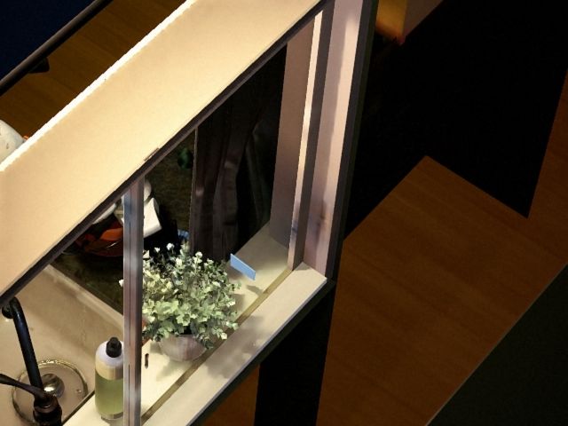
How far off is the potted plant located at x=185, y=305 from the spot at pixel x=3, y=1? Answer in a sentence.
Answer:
I get 4.5 ft.
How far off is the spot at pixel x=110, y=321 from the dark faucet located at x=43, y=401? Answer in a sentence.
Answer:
I get 1.6 ft.
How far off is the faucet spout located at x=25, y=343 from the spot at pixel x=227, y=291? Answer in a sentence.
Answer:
I get 1.3 ft.
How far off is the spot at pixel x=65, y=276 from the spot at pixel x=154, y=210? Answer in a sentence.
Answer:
I get 1.0 ft.
